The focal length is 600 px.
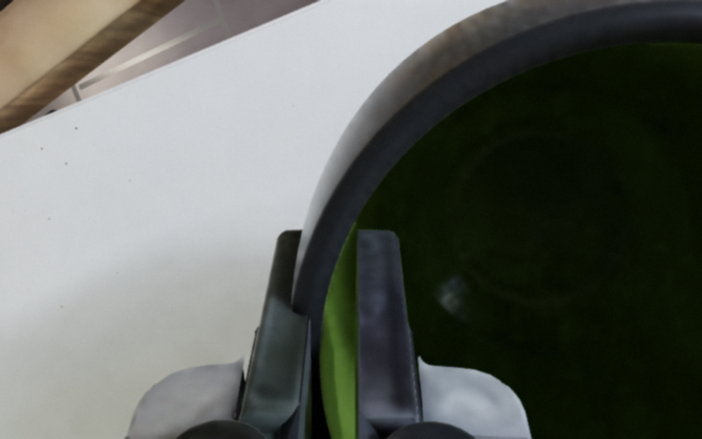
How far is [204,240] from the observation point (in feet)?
0.864

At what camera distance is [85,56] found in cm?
26.8

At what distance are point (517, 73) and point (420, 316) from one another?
0.109 m

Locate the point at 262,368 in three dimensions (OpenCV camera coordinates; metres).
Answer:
(-0.010, 0.017, 0.068)

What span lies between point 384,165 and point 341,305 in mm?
66

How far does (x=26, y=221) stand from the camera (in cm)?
28.1

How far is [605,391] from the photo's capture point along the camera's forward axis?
15.4cm

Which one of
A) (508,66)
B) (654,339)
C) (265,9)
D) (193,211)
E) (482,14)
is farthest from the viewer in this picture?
(265,9)

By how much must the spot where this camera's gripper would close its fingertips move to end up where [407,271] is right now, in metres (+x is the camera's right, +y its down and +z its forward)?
(0.019, 0.005, 0.071)

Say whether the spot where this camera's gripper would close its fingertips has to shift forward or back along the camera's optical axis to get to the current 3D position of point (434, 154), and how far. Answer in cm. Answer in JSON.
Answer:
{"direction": "forward", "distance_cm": 6.8}

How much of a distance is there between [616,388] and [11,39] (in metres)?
0.273

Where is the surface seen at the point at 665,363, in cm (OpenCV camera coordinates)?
(7.9, 3.6, 15.0)

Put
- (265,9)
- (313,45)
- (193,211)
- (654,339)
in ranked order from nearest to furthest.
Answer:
1. (654,339)
2. (313,45)
3. (193,211)
4. (265,9)

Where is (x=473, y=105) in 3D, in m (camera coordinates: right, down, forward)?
(0.033, -0.031, 0.161)

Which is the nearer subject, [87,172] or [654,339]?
[654,339]

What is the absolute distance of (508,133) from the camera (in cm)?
16.7

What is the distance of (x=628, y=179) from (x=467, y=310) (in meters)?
0.057

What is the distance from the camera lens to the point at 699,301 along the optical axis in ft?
0.492

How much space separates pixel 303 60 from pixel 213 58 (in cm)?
3.9

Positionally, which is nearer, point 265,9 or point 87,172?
point 87,172

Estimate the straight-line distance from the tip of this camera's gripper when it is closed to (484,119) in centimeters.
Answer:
8.5

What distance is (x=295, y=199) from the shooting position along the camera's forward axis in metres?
0.251

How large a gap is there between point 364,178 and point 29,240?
263mm

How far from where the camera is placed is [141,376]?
0.930 feet

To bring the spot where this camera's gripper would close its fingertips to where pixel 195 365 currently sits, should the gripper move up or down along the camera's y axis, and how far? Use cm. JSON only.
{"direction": "down", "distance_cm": 5.8}

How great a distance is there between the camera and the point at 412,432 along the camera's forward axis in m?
0.057

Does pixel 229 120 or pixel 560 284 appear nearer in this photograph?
pixel 560 284
